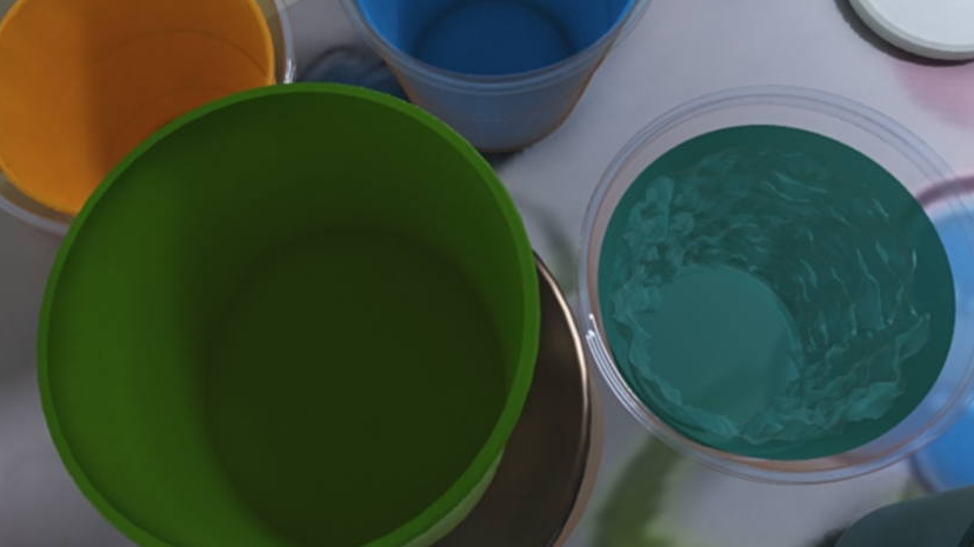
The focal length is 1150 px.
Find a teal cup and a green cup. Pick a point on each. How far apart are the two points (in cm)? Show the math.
Teal cup: pixel (804, 287), depth ~ 28.3 cm
Green cup: pixel (315, 312), depth ~ 17.1 cm
Offset across the image ~ 11.5 cm
Depth offset = 28.3 - 17.1 = 11.2 cm
Straight-line distance = sqrt(offset across the image**2 + depth offset**2) = sqrt(11.5**2 + 11.2**2) = 16.1 cm
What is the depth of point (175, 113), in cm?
34.3
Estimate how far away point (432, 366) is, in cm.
16.6
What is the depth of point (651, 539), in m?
0.29
